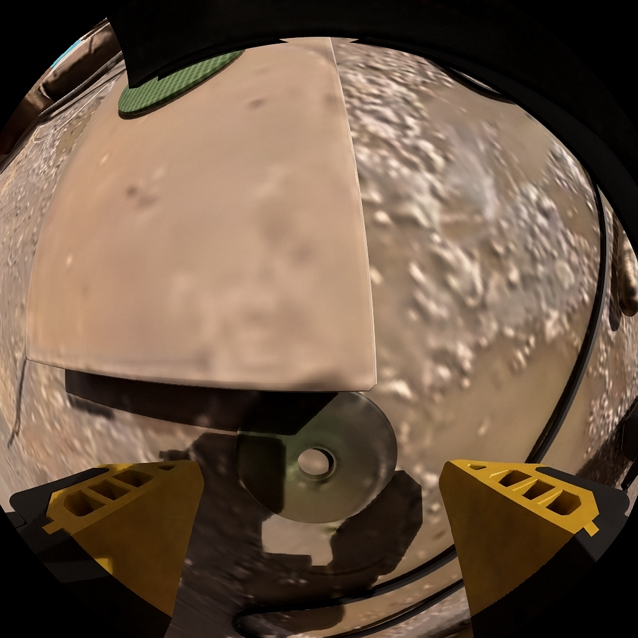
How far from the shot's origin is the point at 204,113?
0.061 m

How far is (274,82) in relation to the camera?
2.36 inches

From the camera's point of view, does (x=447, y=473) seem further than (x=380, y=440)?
No

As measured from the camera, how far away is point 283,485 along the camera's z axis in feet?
0.318

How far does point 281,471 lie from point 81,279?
0.111 metres

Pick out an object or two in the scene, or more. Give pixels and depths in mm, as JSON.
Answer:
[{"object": "black cable", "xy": [571, 397], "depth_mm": 94}, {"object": "grey-green disc", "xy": [277, 430], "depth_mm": 100}, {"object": "light brown block", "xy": [129, 273], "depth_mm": 59}]

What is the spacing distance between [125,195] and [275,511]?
0.144 m

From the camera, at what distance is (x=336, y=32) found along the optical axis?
0.8 centimetres

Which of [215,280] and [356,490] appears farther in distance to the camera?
[356,490]

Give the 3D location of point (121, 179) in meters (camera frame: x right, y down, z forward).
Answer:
(-0.071, -0.050, 0.062)

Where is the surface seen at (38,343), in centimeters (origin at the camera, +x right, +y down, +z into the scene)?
(-12.3, 1.1, 6.2)

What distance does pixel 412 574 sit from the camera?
0.288ft

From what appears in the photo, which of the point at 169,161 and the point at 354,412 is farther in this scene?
the point at 354,412

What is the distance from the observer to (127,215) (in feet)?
0.198

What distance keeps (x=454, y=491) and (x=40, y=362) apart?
0.176 metres

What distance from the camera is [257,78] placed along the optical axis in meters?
0.061

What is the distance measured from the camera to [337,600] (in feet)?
0.280

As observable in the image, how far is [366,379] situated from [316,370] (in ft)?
0.035
